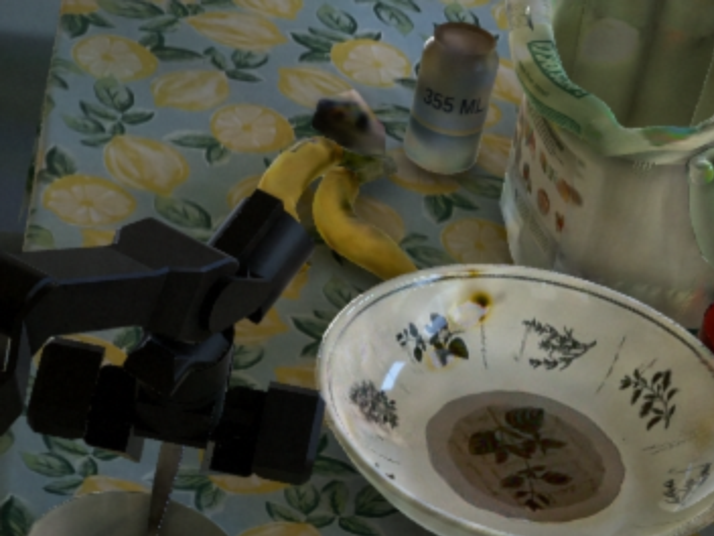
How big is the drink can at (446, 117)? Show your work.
Actual size ≈ 13.1 cm
Edge pixels: (435, 172), (468, 22)
Size in the image = √((468 - 435)² + (172 - 22)²) = 154 px
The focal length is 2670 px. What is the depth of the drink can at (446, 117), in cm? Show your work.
Distance from the camera = focal length × actual size / size in the image = 2670 × 13.1 / 154 = 227.1 cm
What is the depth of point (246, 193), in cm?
222.7
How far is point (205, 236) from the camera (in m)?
2.165
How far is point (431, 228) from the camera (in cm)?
224.1
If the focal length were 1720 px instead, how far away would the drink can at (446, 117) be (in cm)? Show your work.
Distance from the camera = focal length × actual size / size in the image = 1720 × 13.1 / 154 = 146.3 cm
